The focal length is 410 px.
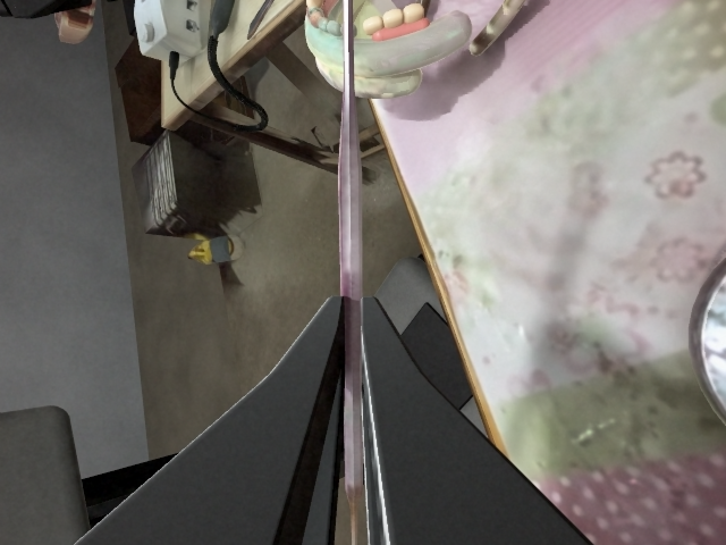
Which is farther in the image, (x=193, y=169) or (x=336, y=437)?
(x=193, y=169)

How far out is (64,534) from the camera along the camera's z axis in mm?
362

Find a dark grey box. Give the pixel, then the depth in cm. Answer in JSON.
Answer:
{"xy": [166, 179], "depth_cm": 147.3}

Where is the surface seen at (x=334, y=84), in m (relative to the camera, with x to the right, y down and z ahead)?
(-0.014, -0.093, 0.203)

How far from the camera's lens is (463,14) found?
0.173 meters

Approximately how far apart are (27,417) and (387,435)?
1.746ft

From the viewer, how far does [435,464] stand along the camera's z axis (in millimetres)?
37

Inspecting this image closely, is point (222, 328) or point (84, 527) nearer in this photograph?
point (84, 527)

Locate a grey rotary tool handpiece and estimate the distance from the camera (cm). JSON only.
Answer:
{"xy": [224, 11], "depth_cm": 63.1}

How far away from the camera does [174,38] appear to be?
0.668 m

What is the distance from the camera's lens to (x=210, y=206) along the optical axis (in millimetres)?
1489

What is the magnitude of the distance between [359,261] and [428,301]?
0.802m

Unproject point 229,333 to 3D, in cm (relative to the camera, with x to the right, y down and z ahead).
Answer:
(-59.0, 26.8, 180.1)

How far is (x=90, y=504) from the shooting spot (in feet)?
1.637

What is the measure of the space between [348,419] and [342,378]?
2.3 cm

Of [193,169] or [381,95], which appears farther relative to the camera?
[193,169]

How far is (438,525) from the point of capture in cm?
3.1

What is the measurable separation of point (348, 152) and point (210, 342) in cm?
200.4

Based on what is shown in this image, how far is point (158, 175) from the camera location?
1.526 m
